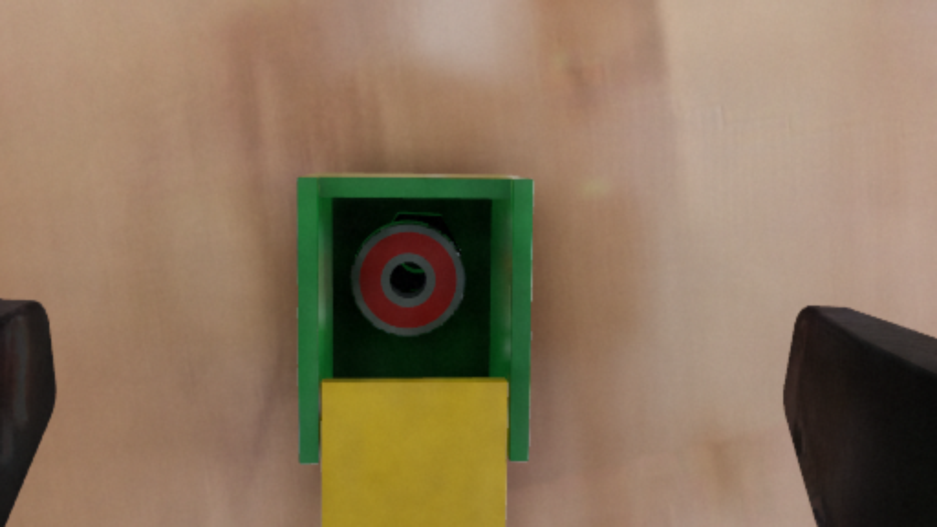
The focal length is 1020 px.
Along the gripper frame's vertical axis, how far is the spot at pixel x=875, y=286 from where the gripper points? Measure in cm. Down by 2.8 cm
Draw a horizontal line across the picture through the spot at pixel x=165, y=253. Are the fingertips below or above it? Below
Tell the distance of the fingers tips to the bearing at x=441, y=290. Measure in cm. ~7.4 cm
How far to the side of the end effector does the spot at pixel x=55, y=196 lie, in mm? Left by 68 mm
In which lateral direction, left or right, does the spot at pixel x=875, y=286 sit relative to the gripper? Right
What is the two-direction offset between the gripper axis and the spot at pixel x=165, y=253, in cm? Left by 4.9 cm, down by 1.9 cm
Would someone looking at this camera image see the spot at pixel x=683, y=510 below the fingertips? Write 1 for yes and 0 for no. 1
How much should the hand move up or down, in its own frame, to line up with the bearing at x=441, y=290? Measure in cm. Down by 2.0 cm
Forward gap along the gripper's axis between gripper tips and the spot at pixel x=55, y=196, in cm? ~8.5 cm
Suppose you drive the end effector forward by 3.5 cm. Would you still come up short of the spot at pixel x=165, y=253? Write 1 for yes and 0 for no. 1
